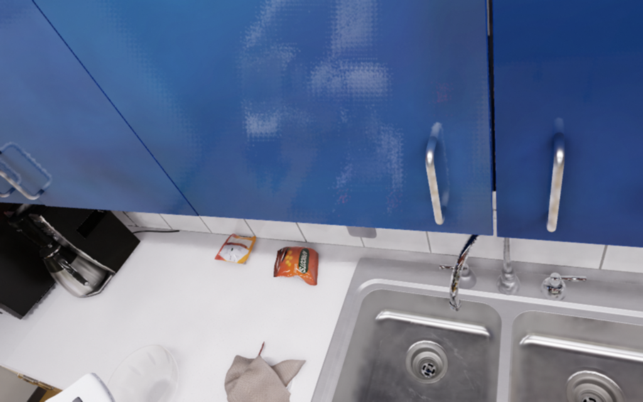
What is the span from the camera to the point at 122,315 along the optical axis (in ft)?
4.517

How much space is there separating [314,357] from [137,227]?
103.7cm

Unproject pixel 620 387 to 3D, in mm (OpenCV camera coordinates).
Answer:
(678, 423, 922)

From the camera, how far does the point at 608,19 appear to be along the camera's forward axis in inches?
10.91

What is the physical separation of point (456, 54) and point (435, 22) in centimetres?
3.3

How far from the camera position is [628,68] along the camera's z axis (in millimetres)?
296

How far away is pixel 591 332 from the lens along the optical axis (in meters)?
0.960

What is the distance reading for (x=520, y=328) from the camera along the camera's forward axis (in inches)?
40.28

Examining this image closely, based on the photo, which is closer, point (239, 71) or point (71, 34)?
point (239, 71)

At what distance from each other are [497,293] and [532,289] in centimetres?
8.1

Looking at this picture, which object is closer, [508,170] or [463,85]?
[463,85]

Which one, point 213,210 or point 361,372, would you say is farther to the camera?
point 361,372

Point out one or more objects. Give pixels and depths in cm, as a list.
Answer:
- orange snack bag (292, 264): 123.0 cm
- steel coffee carafe (84, 278): 140.0 cm
- cupboard door (76, 116): 57.8 cm
- faucet spout (471, 242): 76.7 cm
- brown towel (271, 383): 100.7 cm

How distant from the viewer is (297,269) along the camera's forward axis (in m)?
1.219

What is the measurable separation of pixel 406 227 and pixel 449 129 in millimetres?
167

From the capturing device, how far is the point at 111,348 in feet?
4.229

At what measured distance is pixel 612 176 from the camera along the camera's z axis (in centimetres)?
36.6

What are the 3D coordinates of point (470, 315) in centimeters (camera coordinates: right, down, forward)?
(39.7, 30.5, 108.6)
